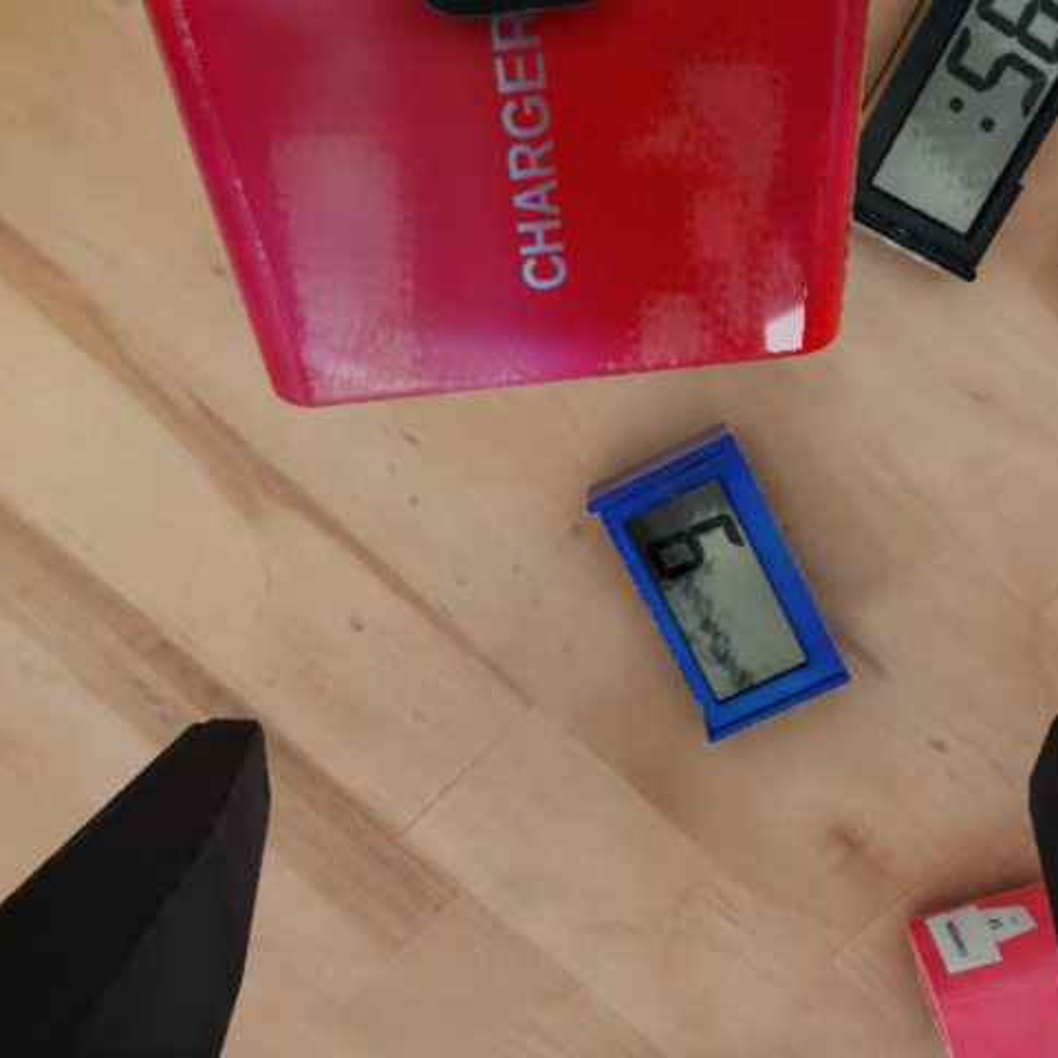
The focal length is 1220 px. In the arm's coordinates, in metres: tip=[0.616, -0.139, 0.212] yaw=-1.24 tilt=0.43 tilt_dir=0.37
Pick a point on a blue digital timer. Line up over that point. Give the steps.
Blue digital timer: at (697, 560)
Where the gripper would land: (617, 385)
Offset right in the picture ≈ 0.016 m
Offset up in the picture ≈ -0.035 m
Picture right, in the arm's axes = (cos(yaw), sin(yaw)) = (cos(-1.24), sin(-1.24)) = (0.325, -0.946)
Picture up, in the arm's axes = (-sin(yaw), cos(yaw)) = (0.946, 0.325)
Move = offset right × picture right + offset up × picture up = 0.016 × (0.325, -0.946) + (-0.035) × (0.946, 0.325) = (-0.028, -0.027) m
Goal = tip + move = (0.616, -0.139) + (-0.028, -0.027) = (0.588, -0.166) m
Distance to move = √((-0.028)² + (-0.027)²) = 0.039 m
Lined up already (within 0.02 m)? 0.039 ≥ 0.02, so no
